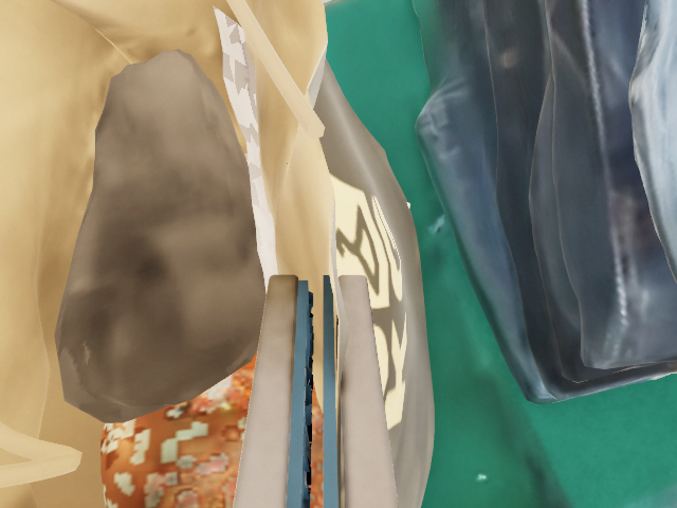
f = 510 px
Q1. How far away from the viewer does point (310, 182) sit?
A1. 4.1 in

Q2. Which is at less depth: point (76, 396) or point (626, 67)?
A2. point (76, 396)

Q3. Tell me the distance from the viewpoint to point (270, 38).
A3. 4.7 in

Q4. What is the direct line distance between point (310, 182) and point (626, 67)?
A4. 7.2 in

